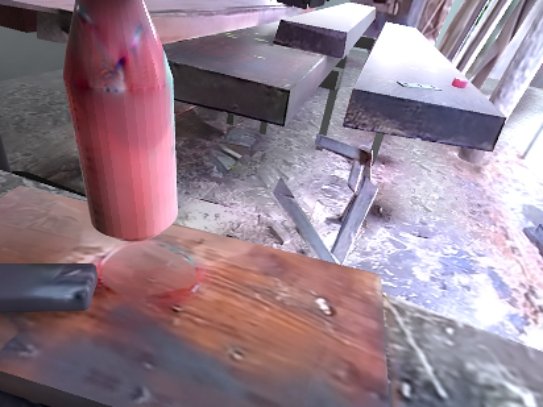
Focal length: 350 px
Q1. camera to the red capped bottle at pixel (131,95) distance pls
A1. 0.178 m

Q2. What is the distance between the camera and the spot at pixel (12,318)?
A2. 0.209 m

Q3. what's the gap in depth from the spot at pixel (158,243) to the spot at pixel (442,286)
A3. 1.184 m

